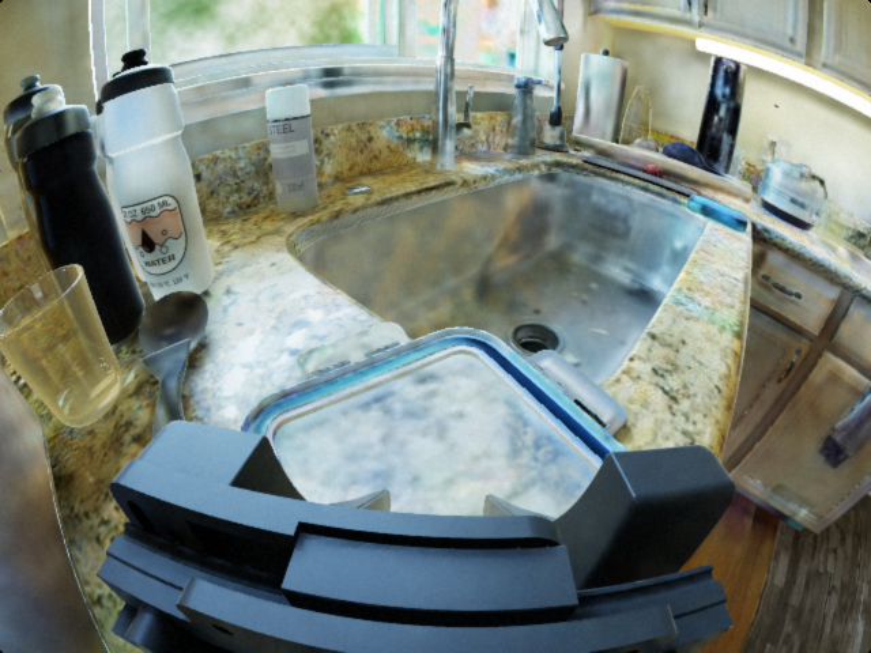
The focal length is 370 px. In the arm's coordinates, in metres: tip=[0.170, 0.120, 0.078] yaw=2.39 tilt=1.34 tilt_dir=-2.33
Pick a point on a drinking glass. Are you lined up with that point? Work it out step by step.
Drinking glass: at (70, 370)
Going straight down, the gripper lands at: (436, 513)
Error right in the image ≈ -0.227 m
Error up in the image ≈ 0.020 m
Image right, in the arm's axes = (cos(yaw), sin(yaw)) = (cos(2.39), sin(2.39)) = (-0.731, 0.683)
Image up, in the arm's axes = (-sin(yaw), cos(yaw)) = (-0.683, -0.731)
Move = error right · image right + error up · image up = -0.227 · (-0.731, 0.683) + 0.020 · (-0.683, -0.731) = (0.152, -0.170) m
Target = tip + move = (0.170, 0.120) + (0.152, -0.170) = (0.322, -0.050) m
Distance to move = √(0.152² + (-0.170)²) = 0.228 m
Lined up (within 0.02 m)? 0.228 ≥ 0.02, so no
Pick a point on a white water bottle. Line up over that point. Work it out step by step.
White water bottle: at (151, 114)
Going straight down, the gripper lands at: (436, 513)
Error right in the image ≈ -0.232 m
Error up in the image ≈ 0.173 m
Image right, in the arm's axes = (cos(yaw), sin(yaw)) = (cos(2.39), sin(2.39)) = (-0.731, 0.683)
Image up, in the arm's axes = (-sin(yaw), cos(yaw)) = (-0.683, -0.731)
Move = error right · image right + error up · image up = -0.232 · (-0.731, 0.683) + 0.173 · (-0.683, -0.731) = (0.051, -0.285) m
Target = tip + move = (0.170, 0.120) + (0.051, -0.285) = (0.221, -0.165) m
Distance to move = √(0.051² + (-0.285)²) = 0.290 m
Lined up to begin with (within 0.02 m)? 0.290 ≥ 0.02, so no
